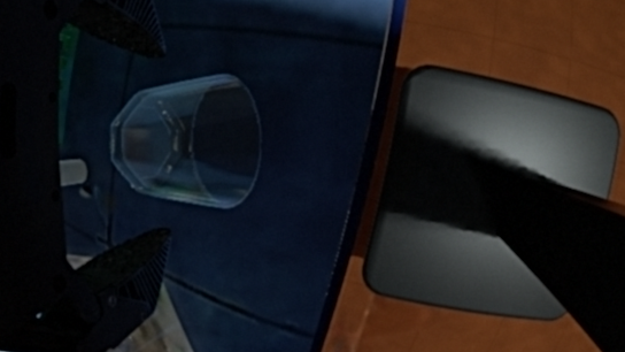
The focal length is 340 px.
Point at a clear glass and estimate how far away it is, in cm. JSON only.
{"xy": [178, 132], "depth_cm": 15.2}
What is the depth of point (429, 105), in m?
0.721
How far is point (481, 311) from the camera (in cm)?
68.1
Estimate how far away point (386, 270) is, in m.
0.749
